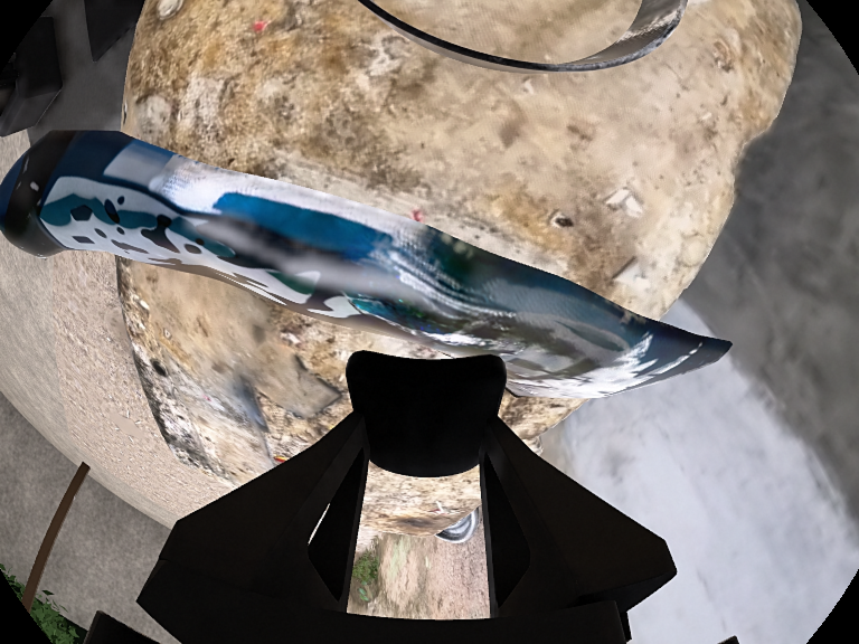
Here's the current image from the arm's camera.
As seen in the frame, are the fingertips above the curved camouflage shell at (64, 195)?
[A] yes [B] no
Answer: B
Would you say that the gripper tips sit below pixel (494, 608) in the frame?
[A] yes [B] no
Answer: B
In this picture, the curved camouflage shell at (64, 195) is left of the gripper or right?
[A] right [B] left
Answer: B
